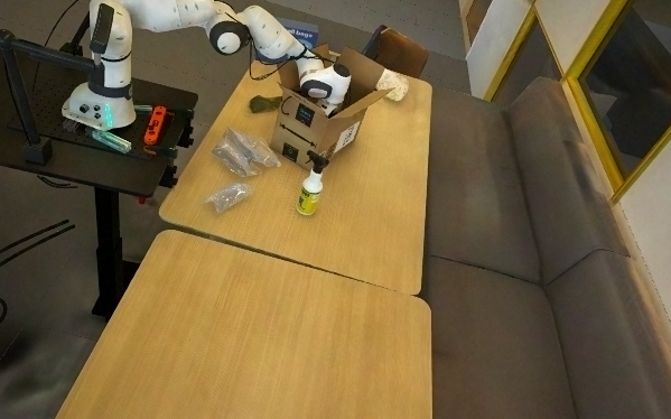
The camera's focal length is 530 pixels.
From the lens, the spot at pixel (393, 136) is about 2.40 m away.
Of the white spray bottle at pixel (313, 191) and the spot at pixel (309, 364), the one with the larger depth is the white spray bottle at pixel (313, 191).
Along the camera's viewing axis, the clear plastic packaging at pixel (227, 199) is 1.78 m out.
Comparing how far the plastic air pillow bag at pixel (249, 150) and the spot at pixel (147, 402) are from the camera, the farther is the plastic air pillow bag at pixel (249, 150).
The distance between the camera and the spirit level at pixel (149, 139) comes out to 1.73 m.
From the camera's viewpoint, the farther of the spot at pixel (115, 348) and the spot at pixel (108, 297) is the spot at pixel (108, 297).
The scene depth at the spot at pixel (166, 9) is 1.49 m.
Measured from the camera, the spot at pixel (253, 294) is 1.58 m away.
